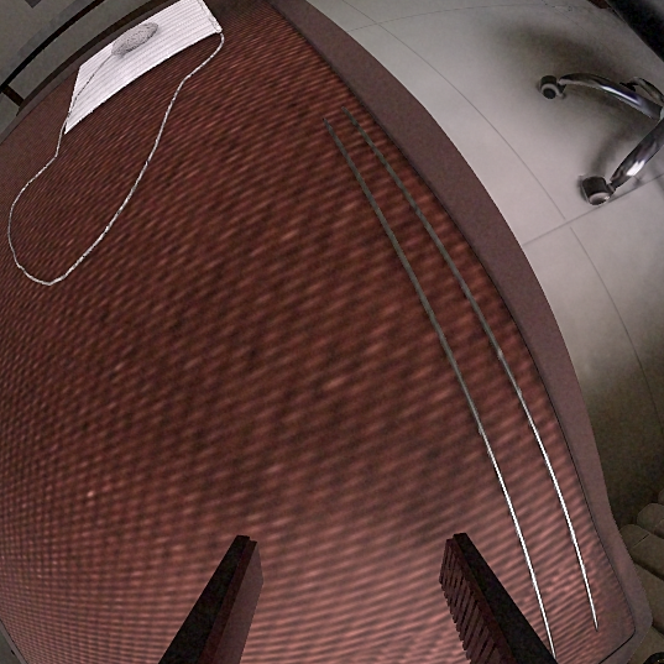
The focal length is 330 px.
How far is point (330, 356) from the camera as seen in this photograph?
0.134 metres

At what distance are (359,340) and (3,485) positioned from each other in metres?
0.303

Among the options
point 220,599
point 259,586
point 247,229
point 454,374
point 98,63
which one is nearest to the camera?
point 220,599

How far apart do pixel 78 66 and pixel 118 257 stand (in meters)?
0.381

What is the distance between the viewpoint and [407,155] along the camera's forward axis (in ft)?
0.472

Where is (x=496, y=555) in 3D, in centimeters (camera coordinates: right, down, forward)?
(6.9, 9.6, 10.8)

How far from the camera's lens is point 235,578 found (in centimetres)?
7.7

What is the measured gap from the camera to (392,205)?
0.141 meters

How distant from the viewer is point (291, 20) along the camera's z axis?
184mm

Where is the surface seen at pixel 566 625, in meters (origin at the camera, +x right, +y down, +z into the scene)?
(0.116, 0.150, 0.091)

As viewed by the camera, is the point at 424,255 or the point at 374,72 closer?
the point at 424,255

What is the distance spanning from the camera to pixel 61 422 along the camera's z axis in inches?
5.97

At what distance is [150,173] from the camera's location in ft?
0.560

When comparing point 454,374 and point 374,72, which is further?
point 374,72

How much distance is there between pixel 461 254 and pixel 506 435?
0.257 ft

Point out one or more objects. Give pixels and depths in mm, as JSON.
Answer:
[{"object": "white knitted fabric", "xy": [178, 27], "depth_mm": 205}, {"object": "black office chair", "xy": [626, 172], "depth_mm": 418}, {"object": "grey metal knitting needle", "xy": [469, 396], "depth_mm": 119}, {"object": "small white yarn ball", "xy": [136, 32], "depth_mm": 196}]

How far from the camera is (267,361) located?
0.138 metres

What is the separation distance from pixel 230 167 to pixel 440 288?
0.125 m
